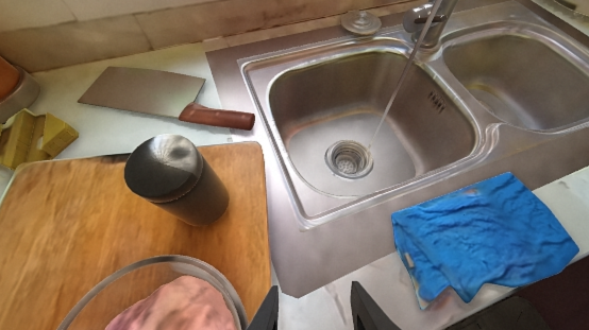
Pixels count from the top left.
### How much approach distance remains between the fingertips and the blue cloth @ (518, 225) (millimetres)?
166 millimetres

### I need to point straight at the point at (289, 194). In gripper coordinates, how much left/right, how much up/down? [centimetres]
2.3 centimetres left, 4.9 centimetres down

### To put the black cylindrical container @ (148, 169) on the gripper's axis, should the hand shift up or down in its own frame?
up

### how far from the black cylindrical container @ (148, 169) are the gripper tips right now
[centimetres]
16.2 centimetres

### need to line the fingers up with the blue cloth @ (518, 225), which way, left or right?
right

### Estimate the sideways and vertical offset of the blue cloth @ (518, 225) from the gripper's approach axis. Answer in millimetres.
270 millimetres right, 75 millimetres down

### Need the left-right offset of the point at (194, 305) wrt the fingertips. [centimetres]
10.0 centimetres left

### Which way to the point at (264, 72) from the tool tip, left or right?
left

